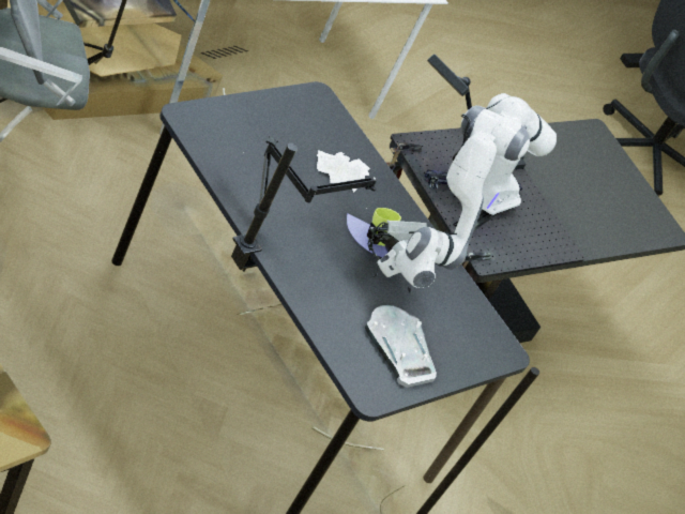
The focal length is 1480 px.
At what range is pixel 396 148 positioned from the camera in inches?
199.91

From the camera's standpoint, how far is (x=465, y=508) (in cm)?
514.2

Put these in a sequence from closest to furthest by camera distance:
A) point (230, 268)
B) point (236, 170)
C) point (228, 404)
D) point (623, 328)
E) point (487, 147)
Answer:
point (487, 147)
point (236, 170)
point (228, 404)
point (230, 268)
point (623, 328)

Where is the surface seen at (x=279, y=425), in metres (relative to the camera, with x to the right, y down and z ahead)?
(-0.216, 0.580, 5.088)

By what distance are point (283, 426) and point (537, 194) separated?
1.211m

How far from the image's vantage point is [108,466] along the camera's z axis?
4725 mm

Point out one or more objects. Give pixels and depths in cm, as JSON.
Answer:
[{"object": "tapered plate", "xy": [392, 333], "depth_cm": 449.8}, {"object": "crumpled white sheet", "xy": [340, 170], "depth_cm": 490.3}, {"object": "black pole", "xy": [247, 241], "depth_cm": 452.9}]

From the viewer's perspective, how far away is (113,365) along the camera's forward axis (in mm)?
5002

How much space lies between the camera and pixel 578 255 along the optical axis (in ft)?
16.659

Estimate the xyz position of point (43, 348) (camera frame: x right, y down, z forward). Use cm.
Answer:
(-100.0, 30.6, 494.3)

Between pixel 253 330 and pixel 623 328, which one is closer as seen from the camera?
pixel 253 330

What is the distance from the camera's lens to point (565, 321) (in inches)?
235.48

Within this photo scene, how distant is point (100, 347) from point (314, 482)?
95.9cm

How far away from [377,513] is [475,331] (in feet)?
2.523

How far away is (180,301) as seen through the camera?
5303 millimetres

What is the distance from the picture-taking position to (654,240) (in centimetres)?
530.7

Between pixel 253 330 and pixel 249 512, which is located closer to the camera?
pixel 249 512

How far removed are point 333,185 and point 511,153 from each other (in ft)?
1.808
